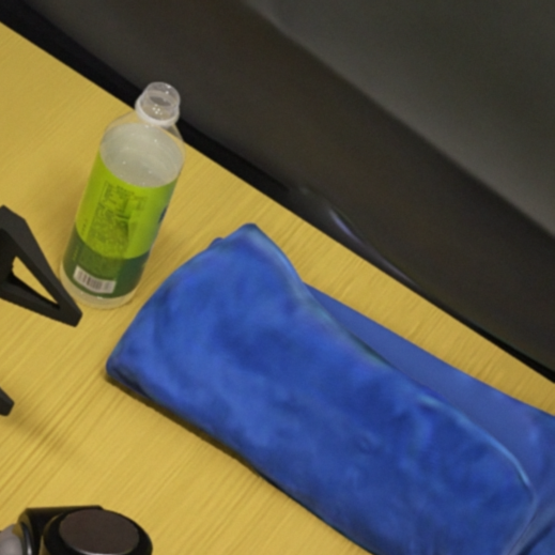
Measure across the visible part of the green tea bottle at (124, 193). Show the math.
True size ~ 6.3 cm
Endpoints: (86, 180), (166, 208)
Size in the image = sqrt((166 - 86)**2 + (208 - 180)**2) = 85 px
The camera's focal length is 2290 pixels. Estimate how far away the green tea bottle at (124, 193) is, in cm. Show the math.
Distance = focal length * true size / size in the image = 2290 * 6.3 / 85 = 169.7 cm
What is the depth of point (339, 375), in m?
1.75
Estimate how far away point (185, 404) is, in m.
1.71
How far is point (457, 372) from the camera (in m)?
1.82
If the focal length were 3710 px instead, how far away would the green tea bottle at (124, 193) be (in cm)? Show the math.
Distance = focal length * true size / size in the image = 3710 * 6.3 / 85 = 275.0 cm
